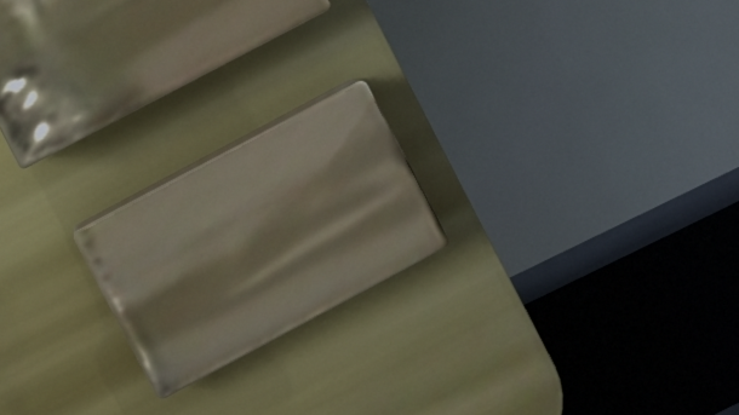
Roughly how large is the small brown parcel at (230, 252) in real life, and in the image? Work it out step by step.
True span ≈ 13.5 cm
Endpoints: (113, 315), (406, 159)
Span in the image = √((406 − 113)² + (315 − 159)²) = 332 px
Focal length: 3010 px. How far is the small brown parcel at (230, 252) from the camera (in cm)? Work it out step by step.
Distance = focal length × true span / span in the image = 3010 × 13.5 / 332 = 122.4 cm
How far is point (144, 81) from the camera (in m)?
1.193
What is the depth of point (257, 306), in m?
1.227
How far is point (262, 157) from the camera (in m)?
1.229
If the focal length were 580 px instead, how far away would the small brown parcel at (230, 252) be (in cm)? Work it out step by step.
Distance = focal length × true span / span in the image = 580 × 13.5 / 332 = 23.6 cm
